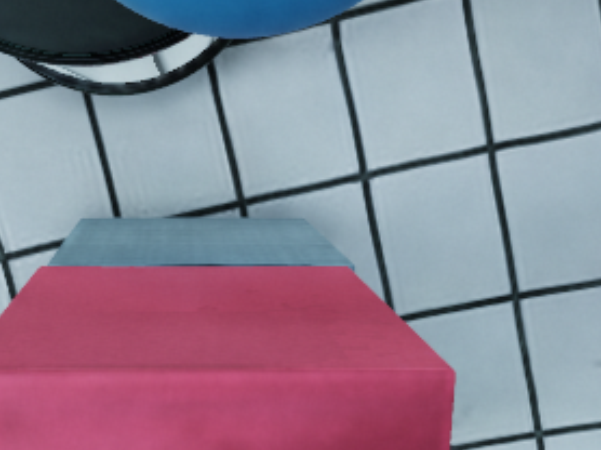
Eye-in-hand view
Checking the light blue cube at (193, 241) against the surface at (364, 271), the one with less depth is the light blue cube at (193, 241).
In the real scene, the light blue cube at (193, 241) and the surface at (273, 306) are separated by 6.5 cm, point to point.
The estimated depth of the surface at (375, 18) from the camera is 24.4 cm.
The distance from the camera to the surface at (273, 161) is 24.5 cm.
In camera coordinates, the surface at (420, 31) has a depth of 24.6 cm.
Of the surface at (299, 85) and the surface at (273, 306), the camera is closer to the surface at (273, 306).
